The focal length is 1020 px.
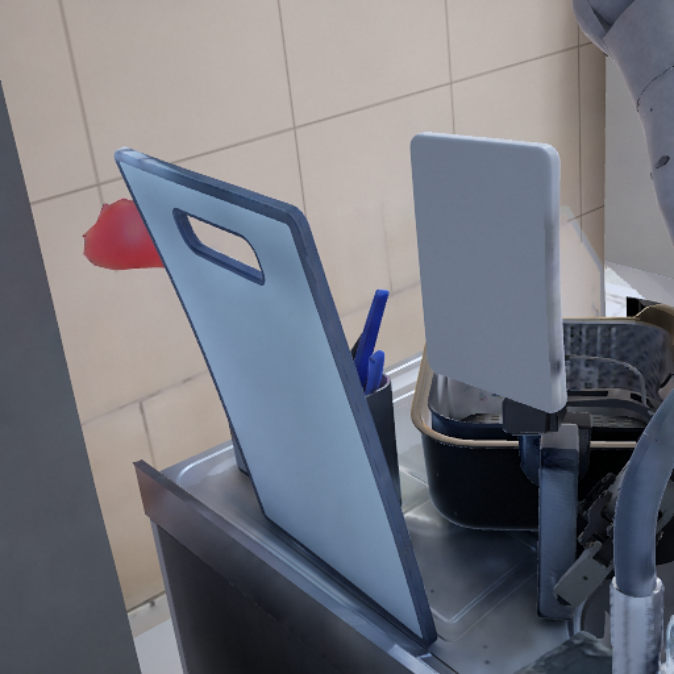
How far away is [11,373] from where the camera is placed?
36.08 inches

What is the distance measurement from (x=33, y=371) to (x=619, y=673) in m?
0.608

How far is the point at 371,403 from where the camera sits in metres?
0.856

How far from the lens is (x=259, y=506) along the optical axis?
0.920 m

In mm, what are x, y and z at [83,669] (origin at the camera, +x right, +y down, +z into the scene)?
(-262, 343, 1056)

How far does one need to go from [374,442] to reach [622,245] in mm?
2087

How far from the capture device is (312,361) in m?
0.650

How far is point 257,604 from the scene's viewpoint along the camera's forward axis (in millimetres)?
860

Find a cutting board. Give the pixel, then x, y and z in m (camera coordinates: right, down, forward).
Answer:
(307, 382), at (-0.020, 0.030, 0.678)

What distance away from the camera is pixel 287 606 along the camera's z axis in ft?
2.665

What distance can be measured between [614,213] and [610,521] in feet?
6.503

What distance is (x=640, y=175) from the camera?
2480 mm

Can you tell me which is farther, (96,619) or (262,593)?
(96,619)

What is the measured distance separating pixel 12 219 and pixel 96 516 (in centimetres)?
31.7

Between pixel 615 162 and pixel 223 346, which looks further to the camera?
pixel 615 162

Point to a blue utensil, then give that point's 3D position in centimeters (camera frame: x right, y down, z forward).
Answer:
(378,367), at (3.4, 2.5, 83.0)

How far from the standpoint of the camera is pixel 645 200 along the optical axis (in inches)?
98.13

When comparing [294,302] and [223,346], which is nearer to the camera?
[294,302]

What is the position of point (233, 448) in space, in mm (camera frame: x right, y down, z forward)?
(-101, 108, 995)
